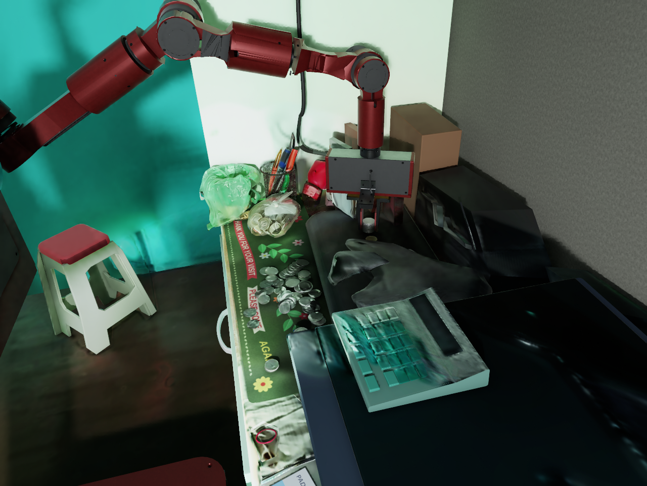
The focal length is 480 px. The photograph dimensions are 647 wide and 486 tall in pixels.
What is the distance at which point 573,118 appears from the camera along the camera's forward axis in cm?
72.6

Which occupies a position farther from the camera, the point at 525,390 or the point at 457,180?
the point at 457,180

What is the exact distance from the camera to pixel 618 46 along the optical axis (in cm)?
62.5

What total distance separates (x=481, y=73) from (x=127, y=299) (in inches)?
68.48

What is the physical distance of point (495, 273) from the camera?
2.521 feet

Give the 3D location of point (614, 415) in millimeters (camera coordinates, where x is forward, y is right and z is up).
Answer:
(435, 265, -157)

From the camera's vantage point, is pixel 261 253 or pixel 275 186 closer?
pixel 261 253

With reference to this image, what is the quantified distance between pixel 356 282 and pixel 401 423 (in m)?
0.409

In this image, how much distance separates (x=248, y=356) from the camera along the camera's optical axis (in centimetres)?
74.0

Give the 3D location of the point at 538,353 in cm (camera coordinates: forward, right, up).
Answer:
(50.0, 22.5, -11.5)

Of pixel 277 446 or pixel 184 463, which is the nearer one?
pixel 277 446

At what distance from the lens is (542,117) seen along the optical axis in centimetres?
79.7

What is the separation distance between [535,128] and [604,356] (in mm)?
458

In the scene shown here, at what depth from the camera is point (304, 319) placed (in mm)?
804

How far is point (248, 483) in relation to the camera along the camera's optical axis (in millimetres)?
623

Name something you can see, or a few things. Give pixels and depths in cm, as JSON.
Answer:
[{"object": "calculator", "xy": [430, 365], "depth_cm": 47.3}, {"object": "plastic stool", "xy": [90, 248], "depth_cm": 189.3}, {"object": "green plastic bag", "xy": [228, 194], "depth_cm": 102.5}]

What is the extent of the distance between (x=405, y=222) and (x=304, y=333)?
513 millimetres

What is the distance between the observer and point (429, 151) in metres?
0.953
